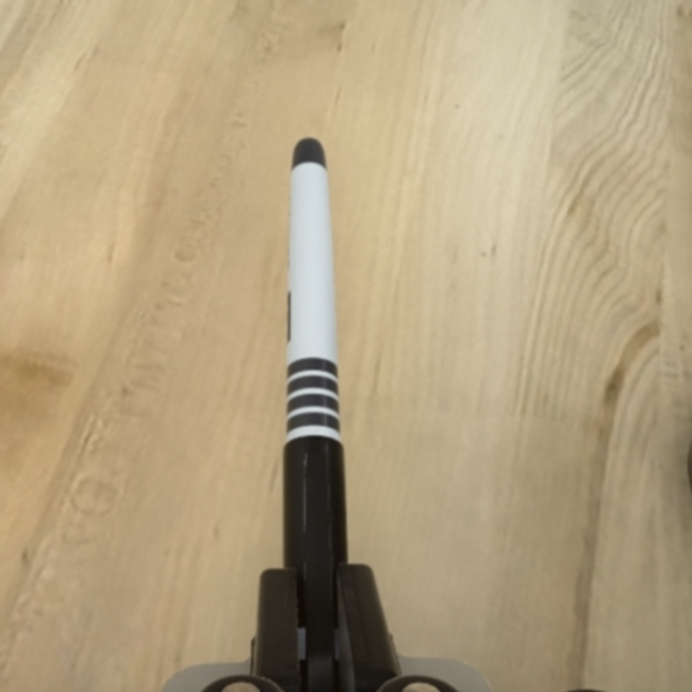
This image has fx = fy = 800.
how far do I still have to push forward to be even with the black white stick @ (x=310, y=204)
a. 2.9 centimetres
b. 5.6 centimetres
b
